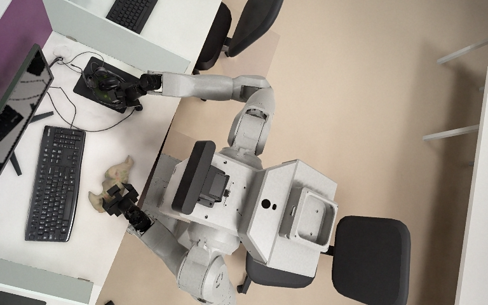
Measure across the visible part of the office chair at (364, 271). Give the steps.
True size ~ 43.5 cm
Edges: (363, 303), (367, 216)
Size in pixels = sqrt((367 - 363)**2 + (303 - 216)**2) = 87 px
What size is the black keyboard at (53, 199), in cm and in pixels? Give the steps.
True size ~ 44.7 cm
Edges: (47, 241), (66, 127)
Size in pixels = sqrt((66 - 47)**2 + (241 - 127)**2) = 116 px
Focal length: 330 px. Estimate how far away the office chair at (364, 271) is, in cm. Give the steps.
Depth = focal length * true size / size in pixels = 330 * 43.5 / 87 = 165.0 cm
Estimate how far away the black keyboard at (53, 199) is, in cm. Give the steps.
Depth = focal length * true size / size in pixels = 330 * 44.7 / 116 = 127.2 cm
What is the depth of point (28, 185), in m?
1.265
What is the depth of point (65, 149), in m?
1.314
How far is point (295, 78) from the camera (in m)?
2.693
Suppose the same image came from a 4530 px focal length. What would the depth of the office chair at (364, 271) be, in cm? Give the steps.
Depth = focal length * true size / size in pixels = 4530 * 43.5 / 87 = 2265.0 cm
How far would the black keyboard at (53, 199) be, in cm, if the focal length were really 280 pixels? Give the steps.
Depth = focal length * true size / size in pixels = 280 * 44.7 / 116 = 107.9 cm
